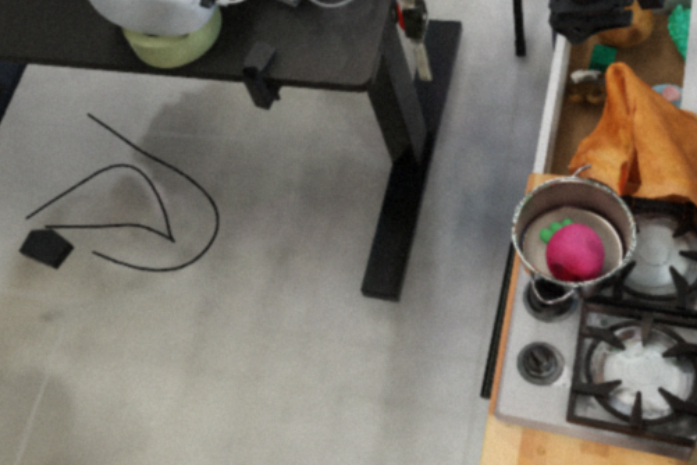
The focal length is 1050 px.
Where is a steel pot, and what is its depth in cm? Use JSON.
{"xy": [578, 195], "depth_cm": 121.1}
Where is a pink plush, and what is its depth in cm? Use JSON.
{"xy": [572, 255], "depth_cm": 115.3}
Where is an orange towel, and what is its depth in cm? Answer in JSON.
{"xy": [694, 158], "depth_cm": 118.0}
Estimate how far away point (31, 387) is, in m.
2.02
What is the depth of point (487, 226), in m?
1.91
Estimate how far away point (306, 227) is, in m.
2.03
